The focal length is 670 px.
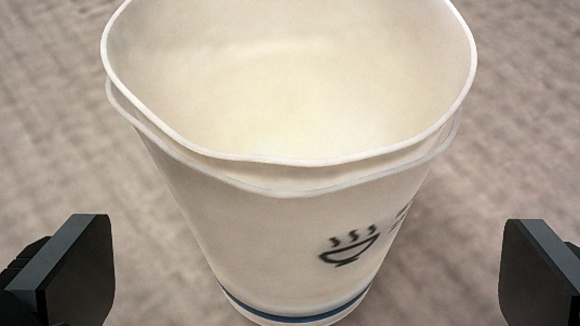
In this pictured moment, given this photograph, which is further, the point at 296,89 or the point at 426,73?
the point at 296,89

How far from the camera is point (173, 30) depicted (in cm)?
16.6

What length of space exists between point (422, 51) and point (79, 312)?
0.319ft

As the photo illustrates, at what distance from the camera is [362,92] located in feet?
0.618

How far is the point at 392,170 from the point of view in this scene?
0.421ft

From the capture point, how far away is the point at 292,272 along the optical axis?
0.159 meters

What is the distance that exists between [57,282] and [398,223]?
0.080m

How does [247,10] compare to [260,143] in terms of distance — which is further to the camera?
[260,143]

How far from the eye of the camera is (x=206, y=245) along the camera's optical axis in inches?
6.56

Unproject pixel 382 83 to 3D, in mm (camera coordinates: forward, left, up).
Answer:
(181, -25, 22)

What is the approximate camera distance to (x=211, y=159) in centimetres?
12.6

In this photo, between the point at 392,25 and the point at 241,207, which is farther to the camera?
the point at 392,25

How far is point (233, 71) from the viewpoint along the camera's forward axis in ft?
0.609

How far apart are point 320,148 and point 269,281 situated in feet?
0.190

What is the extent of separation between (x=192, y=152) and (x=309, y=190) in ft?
0.076

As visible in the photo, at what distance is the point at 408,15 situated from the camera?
16.3cm

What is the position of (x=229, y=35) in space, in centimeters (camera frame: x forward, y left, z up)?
(17.7, 1.6, 3.4)

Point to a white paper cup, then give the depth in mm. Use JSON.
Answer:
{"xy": [305, 253], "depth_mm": 150}
